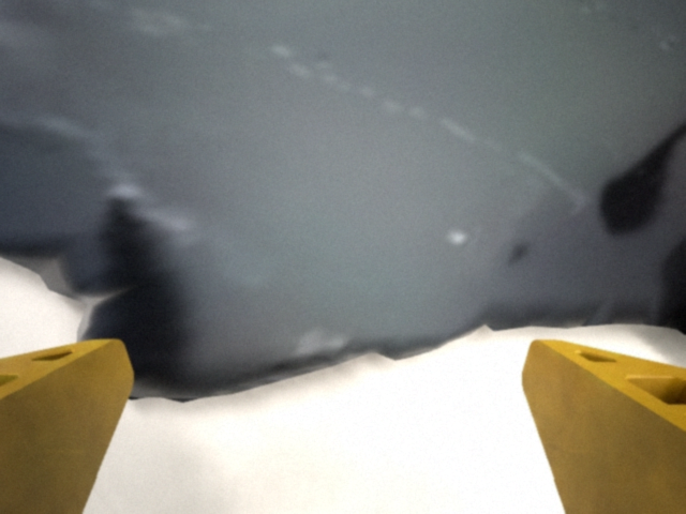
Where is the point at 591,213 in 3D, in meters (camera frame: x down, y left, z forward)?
(-0.020, -0.116, 0.183)

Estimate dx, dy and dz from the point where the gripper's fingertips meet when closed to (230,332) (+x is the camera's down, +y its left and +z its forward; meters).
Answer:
(0.008, 0.043, 0.072)

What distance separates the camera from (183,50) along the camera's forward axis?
6.27 inches

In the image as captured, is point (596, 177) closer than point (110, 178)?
No

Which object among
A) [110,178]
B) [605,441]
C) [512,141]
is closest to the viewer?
[605,441]

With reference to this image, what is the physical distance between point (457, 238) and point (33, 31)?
7.48 inches

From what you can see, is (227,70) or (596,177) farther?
(596,177)

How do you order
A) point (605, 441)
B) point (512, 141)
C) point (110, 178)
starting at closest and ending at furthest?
1. point (605, 441)
2. point (110, 178)
3. point (512, 141)

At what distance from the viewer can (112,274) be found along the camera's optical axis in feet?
0.529

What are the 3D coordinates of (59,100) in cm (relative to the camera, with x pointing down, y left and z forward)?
(-6.2, 11.2, 15.4)

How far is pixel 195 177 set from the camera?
15.9cm

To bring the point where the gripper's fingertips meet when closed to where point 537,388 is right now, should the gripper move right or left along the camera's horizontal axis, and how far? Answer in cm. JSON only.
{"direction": "right", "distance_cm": 4.8}

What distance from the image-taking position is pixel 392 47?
6.77 inches

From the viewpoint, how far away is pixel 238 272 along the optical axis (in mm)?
163

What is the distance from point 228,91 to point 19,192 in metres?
0.092

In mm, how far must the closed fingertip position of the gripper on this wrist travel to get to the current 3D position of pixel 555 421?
51

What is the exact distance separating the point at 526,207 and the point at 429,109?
6.2 centimetres

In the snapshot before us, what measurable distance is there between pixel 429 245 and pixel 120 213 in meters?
0.130

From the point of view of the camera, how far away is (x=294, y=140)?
0.164 metres

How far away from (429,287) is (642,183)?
0.393 feet

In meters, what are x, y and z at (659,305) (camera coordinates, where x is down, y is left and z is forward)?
(0.023, -0.150, 0.184)

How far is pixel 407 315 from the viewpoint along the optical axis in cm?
17.1

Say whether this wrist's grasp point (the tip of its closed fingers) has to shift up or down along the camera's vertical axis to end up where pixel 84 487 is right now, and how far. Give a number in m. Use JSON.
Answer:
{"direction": "down", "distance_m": 0.023}

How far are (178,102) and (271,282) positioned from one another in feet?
0.270

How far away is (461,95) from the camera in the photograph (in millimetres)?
176

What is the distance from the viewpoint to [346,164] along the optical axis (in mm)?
167

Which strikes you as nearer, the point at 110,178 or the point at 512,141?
the point at 110,178
